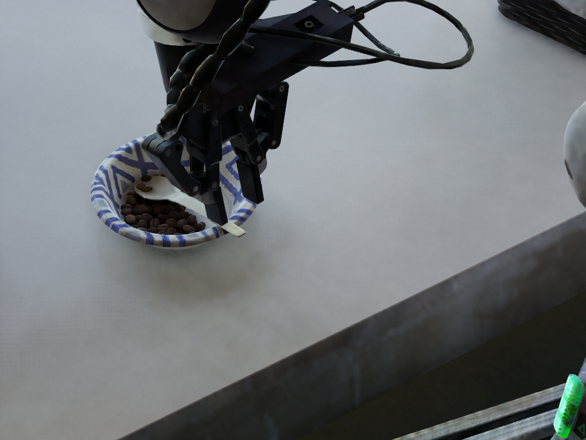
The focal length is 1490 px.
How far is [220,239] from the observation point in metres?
1.338

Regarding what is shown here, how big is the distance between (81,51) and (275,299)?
0.403 metres

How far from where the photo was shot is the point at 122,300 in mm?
1283

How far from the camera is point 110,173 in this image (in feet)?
4.434

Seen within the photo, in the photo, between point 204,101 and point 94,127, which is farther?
point 94,127

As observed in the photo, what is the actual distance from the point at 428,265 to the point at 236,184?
193 mm

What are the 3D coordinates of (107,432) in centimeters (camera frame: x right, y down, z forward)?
(-14.7, 16.8, 118.0)

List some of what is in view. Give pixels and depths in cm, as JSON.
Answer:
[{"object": "coffee beans", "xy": [127, 213], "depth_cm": 134.1}]

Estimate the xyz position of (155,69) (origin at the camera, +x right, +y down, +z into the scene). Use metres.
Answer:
(-0.140, -0.154, 1.516)

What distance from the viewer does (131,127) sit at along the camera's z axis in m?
1.449

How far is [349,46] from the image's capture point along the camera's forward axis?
3.633ft

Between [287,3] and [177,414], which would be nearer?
[177,414]

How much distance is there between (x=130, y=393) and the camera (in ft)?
3.965

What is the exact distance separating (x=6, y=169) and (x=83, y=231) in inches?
4.57

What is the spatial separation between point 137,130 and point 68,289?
0.713 feet

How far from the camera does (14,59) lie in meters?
1.526

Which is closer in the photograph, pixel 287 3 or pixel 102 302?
pixel 102 302

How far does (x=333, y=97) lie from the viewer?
4.867ft
